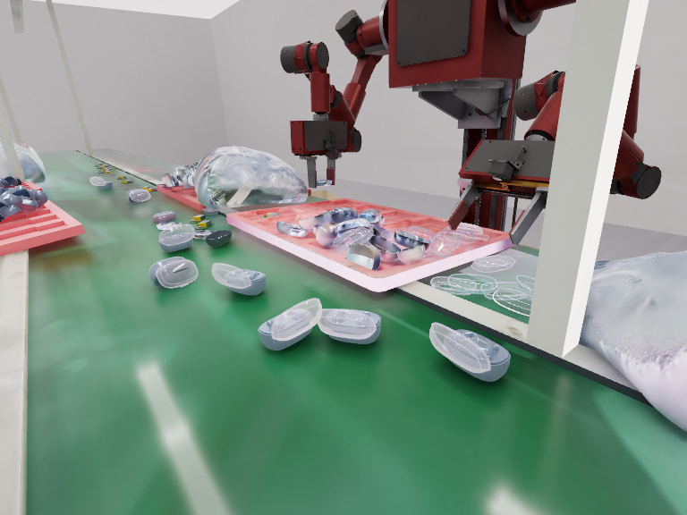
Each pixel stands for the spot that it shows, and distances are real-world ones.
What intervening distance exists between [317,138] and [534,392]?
727 mm

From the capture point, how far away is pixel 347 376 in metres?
0.370

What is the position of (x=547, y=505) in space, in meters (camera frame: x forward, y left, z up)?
(0.242, -0.131, -0.160)

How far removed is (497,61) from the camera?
892 mm

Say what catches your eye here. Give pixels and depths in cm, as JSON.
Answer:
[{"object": "clear shell", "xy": [519, 302], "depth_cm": 48.2}, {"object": "finished case", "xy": [164, 274], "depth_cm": 56.6}]

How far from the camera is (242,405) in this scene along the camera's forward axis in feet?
1.115

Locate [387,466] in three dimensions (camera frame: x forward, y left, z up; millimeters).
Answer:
(275, -32, -152)

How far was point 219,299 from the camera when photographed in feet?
1.779

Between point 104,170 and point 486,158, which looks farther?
point 104,170

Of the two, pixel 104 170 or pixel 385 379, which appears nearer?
pixel 385 379

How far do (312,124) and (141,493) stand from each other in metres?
0.778

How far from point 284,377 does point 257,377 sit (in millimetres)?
27

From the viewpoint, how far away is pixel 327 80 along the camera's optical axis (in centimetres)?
87.9

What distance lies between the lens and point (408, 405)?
1.085ft

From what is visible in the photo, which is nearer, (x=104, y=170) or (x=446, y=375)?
(x=446, y=375)

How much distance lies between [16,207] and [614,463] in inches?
46.85

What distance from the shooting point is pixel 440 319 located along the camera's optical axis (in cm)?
46.4

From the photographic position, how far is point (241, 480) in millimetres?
269
